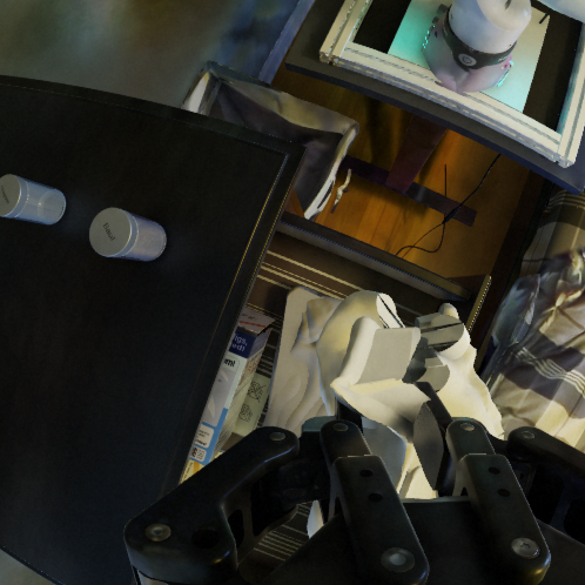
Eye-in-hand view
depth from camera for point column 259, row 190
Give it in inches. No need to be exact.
18 inches

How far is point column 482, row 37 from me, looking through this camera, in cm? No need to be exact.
52 centimetres

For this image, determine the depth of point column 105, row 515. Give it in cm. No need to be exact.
47 centimetres

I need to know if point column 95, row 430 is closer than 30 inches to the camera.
Yep

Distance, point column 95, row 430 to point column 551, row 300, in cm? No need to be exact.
101 centimetres

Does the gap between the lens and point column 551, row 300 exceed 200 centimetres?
Nope

